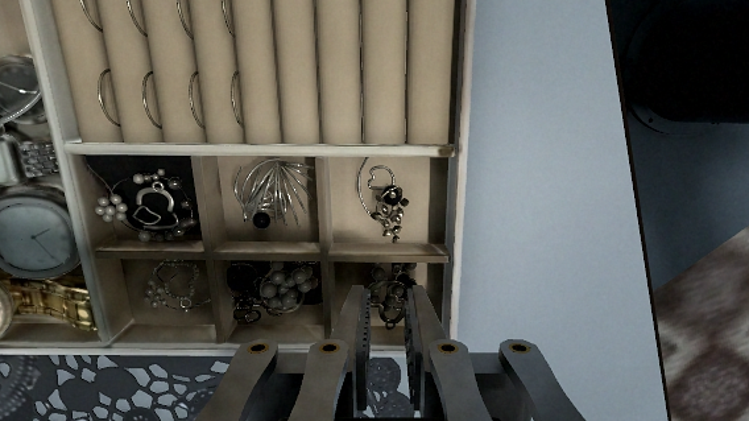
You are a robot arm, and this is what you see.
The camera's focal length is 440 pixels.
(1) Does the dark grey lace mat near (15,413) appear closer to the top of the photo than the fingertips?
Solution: No.
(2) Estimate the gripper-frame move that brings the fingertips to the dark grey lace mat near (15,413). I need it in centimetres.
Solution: Move the gripper 19.7 cm left, 7.1 cm down and 2.8 cm forward.
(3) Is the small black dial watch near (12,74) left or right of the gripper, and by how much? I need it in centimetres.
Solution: 14.2 cm left or so.
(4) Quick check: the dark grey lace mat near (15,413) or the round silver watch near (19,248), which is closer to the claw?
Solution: Nearer: the round silver watch
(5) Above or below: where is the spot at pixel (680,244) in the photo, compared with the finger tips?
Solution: In the photo, the spot at pixel (680,244) is above the finger tips.
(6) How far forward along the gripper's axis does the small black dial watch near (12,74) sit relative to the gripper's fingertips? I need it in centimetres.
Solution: 1.2 cm from the fingertips.
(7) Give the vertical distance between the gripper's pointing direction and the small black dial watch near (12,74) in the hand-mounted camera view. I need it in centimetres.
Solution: 9.3 cm up in the wrist view.
